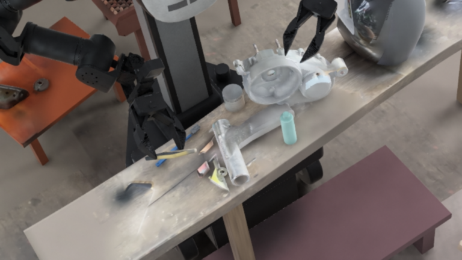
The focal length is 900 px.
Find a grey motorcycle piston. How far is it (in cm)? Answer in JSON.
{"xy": [233, 92], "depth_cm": 255.6}
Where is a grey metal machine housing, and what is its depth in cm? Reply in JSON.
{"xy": [259, 86], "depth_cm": 247.3}
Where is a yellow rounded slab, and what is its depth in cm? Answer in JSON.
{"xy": [186, 151], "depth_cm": 219.8}
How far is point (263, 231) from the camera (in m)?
2.890
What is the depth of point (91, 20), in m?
3.842
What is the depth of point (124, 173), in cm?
251.9
